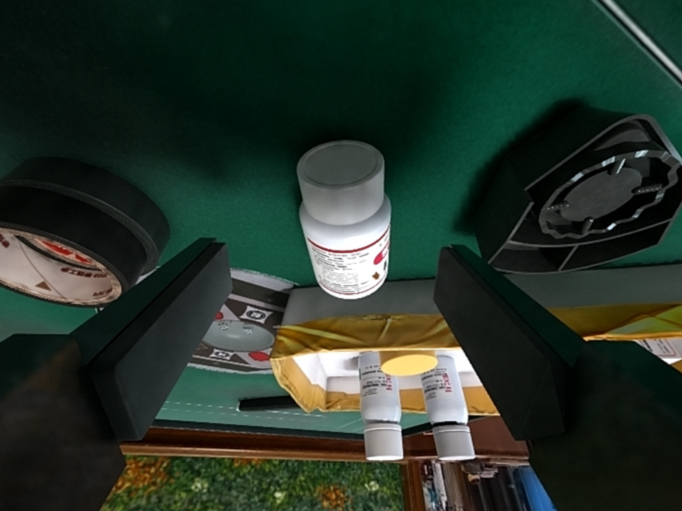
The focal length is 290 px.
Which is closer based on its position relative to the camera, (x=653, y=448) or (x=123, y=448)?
(x=653, y=448)

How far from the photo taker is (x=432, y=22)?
0.08m

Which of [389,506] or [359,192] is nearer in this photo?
[359,192]

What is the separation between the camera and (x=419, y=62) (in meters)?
0.09

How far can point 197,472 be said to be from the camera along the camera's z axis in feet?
3.40

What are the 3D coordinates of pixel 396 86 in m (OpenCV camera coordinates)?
(0.019, -0.057, 0.097)

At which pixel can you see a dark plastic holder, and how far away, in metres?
(606, 192), 0.098 metres

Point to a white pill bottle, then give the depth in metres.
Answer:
(358, 259), 0.111 metres

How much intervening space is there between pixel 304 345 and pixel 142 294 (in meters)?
0.12

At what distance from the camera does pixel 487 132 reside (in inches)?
4.31

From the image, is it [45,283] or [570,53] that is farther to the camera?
[45,283]

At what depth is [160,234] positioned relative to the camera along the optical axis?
13.8 centimetres

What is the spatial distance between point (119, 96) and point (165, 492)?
4.336ft

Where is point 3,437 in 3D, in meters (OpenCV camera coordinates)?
(-0.030, 0.016, 0.026)

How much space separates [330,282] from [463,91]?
87mm

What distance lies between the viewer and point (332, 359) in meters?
0.28

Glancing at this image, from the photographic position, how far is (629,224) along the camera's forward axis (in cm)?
11.0

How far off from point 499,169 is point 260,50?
0.10 m

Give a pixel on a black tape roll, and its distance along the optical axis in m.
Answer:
[121, 262], 0.120 m

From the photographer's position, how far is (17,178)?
10.6 centimetres
